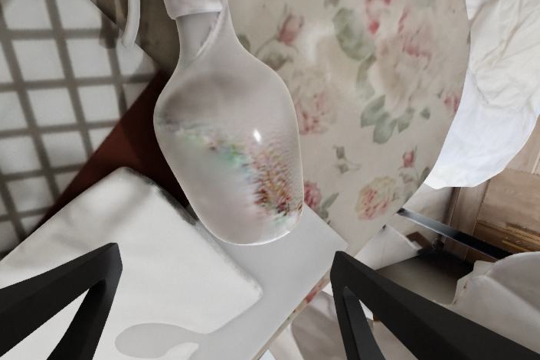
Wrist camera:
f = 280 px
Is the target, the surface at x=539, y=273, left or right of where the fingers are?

right

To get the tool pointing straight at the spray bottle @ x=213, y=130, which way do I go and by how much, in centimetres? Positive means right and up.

(-0.9, 3.8)

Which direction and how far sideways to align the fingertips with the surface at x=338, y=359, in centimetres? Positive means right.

15.1

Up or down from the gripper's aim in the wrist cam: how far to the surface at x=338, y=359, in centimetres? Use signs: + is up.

-34.5

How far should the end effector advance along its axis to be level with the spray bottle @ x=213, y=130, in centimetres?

5.6

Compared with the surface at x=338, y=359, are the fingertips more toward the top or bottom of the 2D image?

top

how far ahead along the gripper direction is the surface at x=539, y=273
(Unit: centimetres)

11.5

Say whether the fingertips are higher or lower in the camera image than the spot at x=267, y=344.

higher

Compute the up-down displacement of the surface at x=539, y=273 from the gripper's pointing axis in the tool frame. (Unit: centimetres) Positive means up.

-12.2

